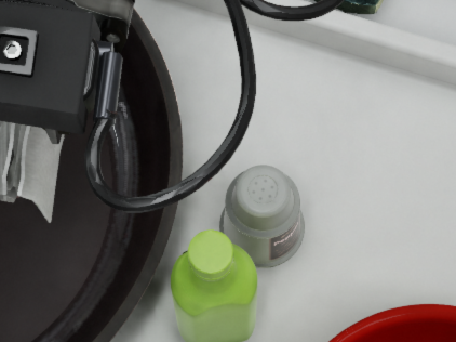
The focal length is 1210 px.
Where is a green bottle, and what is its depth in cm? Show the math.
Position in the image: (211, 320)
Edge pixels: (173, 304), (257, 290)
Size in pixels = sqrt((257 - 173)**2 + (304 - 290)**2) = 85 px
True size ~ 4.2 cm
Distance from the camera = focal length * true size / size in pixels = 1210 * 4.2 / 85 = 59.8 cm
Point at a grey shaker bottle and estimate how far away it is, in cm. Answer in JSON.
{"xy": [265, 208], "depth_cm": 62.0}
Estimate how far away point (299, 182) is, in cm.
69.6
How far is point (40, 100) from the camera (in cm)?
38.4
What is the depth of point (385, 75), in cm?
71.7
